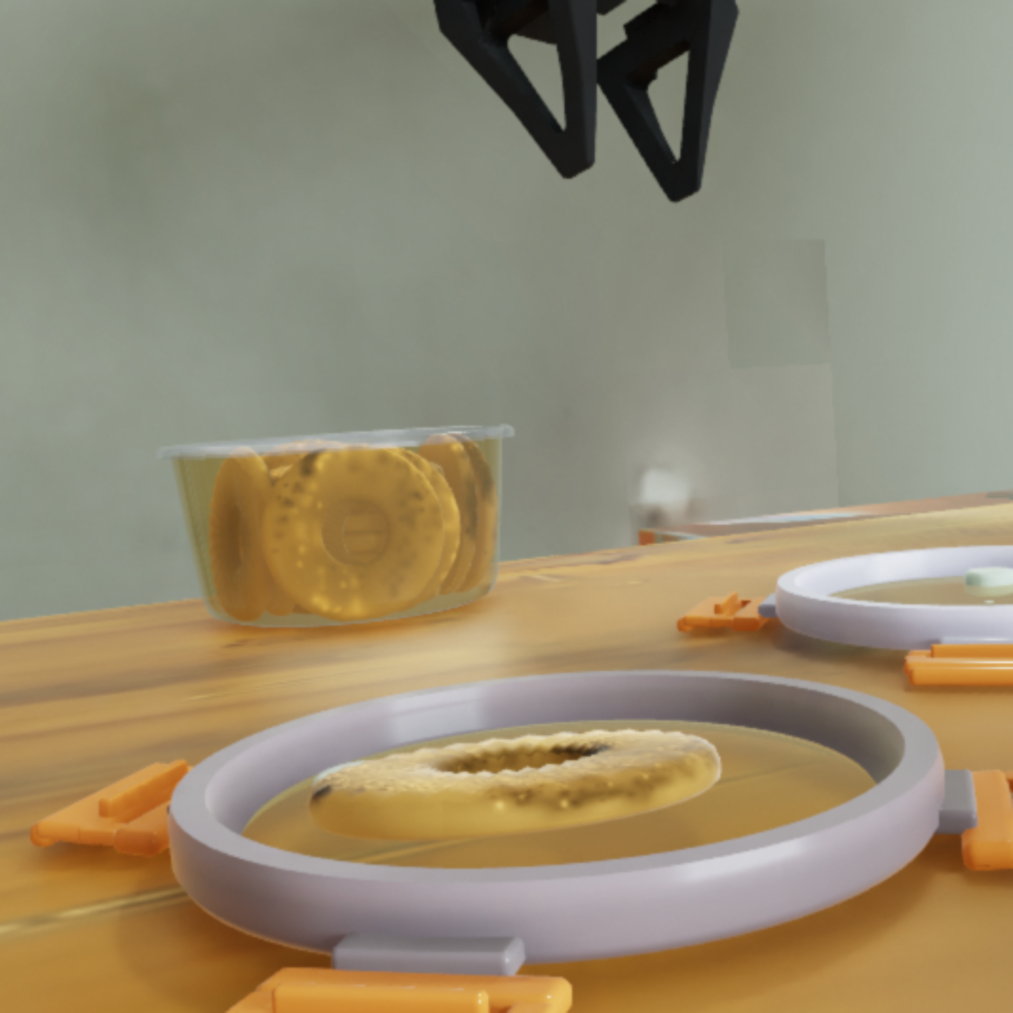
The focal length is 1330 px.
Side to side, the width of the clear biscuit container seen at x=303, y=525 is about 59 mm.
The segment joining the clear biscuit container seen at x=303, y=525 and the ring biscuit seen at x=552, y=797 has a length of 250 mm.
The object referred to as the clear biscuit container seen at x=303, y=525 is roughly 99 mm long.
